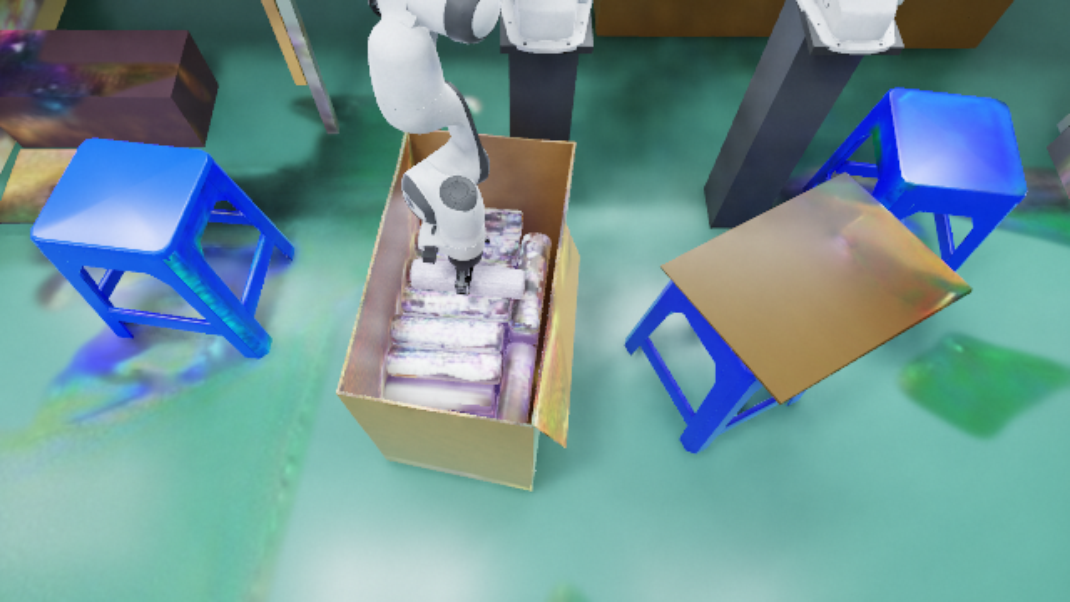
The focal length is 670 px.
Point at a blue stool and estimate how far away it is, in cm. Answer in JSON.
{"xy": [739, 388], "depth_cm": 135.8}
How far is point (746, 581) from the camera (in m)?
1.562
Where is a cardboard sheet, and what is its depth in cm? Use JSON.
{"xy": [840, 276], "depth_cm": 138.7}
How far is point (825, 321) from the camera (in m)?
1.342
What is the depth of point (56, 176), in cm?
197.4
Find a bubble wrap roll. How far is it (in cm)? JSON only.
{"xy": [499, 283], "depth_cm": 146.9}
